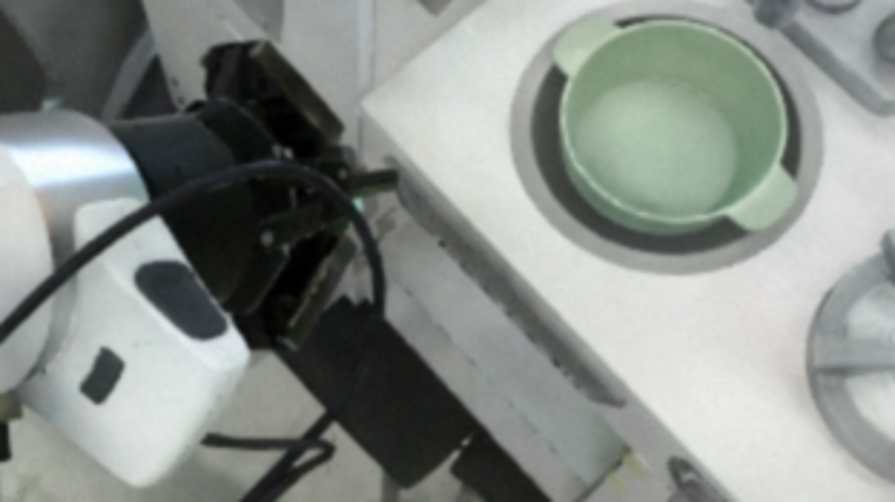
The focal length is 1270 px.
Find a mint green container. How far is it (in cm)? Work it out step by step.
Position in the image: (675, 121)
Endpoints: (559, 128), (785, 120)
Apparent span = √((785 - 559)² + (128 - 120)²) = 226 px
Actual span ≈ 11.9 cm
Depth = focal length · actual span / apparent span = 1270 · 11.9 / 226 = 66.9 cm
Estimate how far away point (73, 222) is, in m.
0.38
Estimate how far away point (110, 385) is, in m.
0.40
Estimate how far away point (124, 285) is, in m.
0.38
